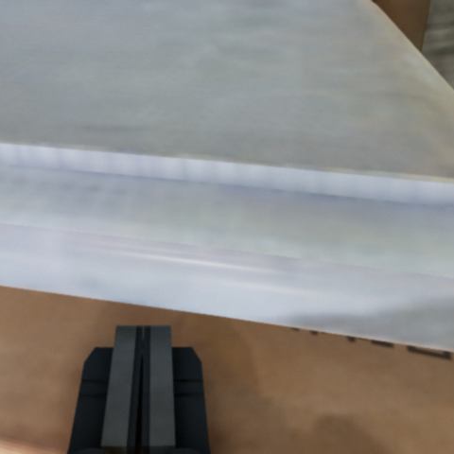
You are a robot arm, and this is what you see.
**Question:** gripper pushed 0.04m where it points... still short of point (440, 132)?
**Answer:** yes

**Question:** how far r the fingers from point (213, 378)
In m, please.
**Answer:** 0.027

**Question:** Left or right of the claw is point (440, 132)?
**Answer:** right

